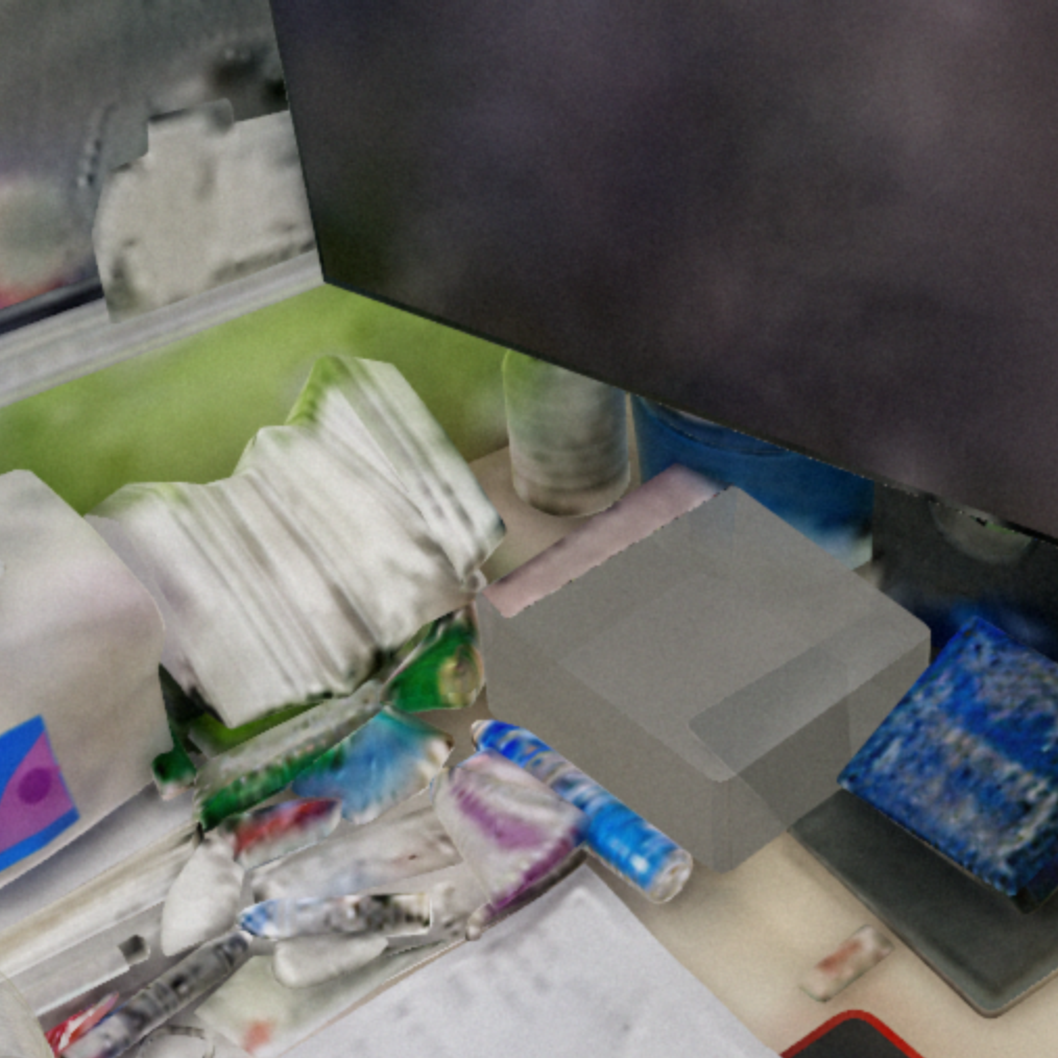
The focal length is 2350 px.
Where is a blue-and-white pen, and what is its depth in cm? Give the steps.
Position in the image: (257, 921)
Edge pixels: (236, 921), (431, 912)
Size in the image = √((431 − 236)² + (921 − 912)²) = 195 px
True size ≈ 7.5 cm
Distance = focal length × true size / size in the image = 2350 × 7.5 / 195 = 90.4 cm
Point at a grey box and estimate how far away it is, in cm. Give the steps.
Position in the image: (677, 597)
Edge pixels: (544, 550), (847, 764)
Size in the image = √((847 − 544)² + (764 − 550)²) = 371 px
True size ≈ 15.7 cm
Distance = focal length × true size / size in the image = 2350 × 15.7 / 371 = 99.4 cm
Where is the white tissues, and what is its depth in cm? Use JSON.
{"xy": [289, 541], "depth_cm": 97.2}
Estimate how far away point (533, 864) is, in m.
0.92
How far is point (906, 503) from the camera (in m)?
1.00
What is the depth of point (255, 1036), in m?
0.88
